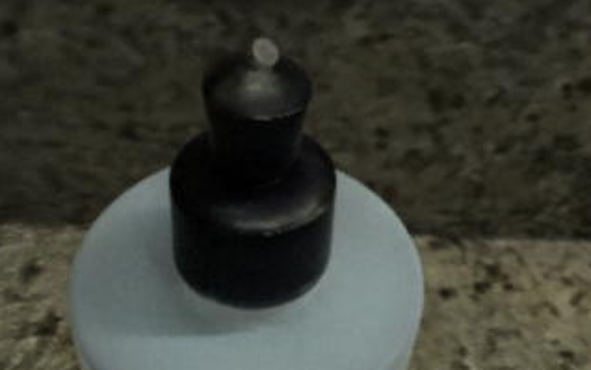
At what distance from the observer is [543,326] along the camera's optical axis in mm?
337

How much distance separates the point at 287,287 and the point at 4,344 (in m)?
0.24

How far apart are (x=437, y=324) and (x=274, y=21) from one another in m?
0.15

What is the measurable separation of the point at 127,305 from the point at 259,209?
31 millimetres

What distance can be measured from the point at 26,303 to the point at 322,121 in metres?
0.15

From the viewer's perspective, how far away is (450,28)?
290 mm

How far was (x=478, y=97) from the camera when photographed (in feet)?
1.03

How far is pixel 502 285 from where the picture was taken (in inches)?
13.92

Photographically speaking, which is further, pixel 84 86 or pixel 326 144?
pixel 326 144

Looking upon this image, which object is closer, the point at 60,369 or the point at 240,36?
the point at 240,36

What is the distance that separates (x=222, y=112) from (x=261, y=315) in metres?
0.04

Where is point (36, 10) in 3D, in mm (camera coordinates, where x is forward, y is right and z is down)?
(286, -98, -66)

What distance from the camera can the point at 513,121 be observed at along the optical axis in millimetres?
322

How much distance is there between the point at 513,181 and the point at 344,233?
0.23 m

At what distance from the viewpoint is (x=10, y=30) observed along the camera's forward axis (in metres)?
0.29

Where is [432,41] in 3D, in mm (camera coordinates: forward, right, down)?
(294, 55, -58)

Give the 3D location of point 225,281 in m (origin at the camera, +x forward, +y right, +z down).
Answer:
(0.115, -0.010, 0.014)

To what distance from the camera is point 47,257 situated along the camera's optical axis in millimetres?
355

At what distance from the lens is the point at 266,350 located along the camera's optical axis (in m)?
0.12

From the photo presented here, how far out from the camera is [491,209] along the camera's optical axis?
361 mm
